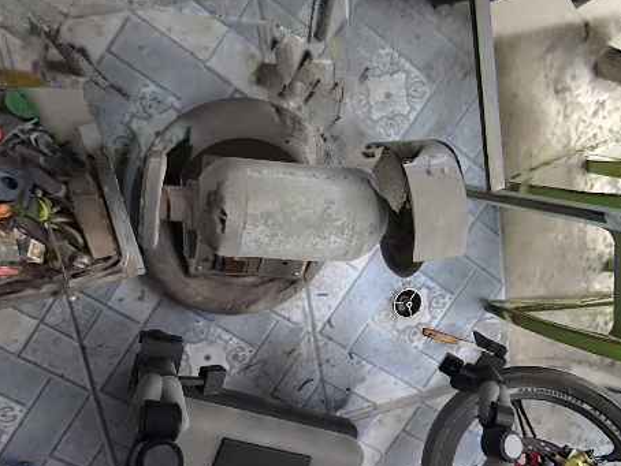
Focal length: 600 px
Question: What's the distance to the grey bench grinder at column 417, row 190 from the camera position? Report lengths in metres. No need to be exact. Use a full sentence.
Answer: The depth of the grey bench grinder at column 417, row 190 is 0.88 m.

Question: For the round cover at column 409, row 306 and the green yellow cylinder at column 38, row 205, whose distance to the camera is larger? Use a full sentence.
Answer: Comparing how far the round cover at column 409, row 306 and the green yellow cylinder at column 38, row 205 are from the camera, the farther is the round cover.

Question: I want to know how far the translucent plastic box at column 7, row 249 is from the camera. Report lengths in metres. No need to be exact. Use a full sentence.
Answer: The translucent plastic box at column 7, row 249 appears at a camera distance of 0.96 m.

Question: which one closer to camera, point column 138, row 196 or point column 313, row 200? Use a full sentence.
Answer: Measured from the camera, the closer of point column 138, row 196 and point column 313, row 200 is point column 313, row 200.

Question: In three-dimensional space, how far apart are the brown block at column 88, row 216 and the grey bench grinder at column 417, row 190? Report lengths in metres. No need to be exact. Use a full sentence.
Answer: The distance from the brown block at column 88, row 216 to the grey bench grinder at column 417, row 190 is 0.54 m.

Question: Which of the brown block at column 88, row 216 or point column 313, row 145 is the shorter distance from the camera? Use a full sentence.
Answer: Looking at the brown block at column 88, row 216 and point column 313, row 145, what sits nearer the lens is the brown block at column 88, row 216.

